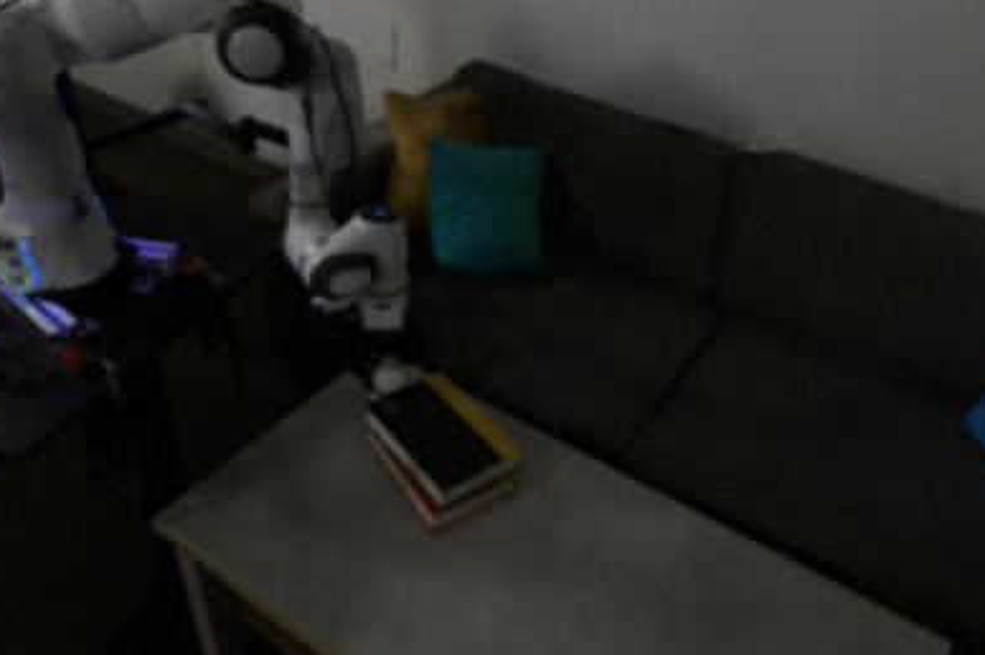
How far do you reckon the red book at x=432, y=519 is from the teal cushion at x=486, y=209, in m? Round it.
0.8m

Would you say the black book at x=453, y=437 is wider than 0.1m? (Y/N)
Y

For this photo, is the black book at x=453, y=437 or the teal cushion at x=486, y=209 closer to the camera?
The black book

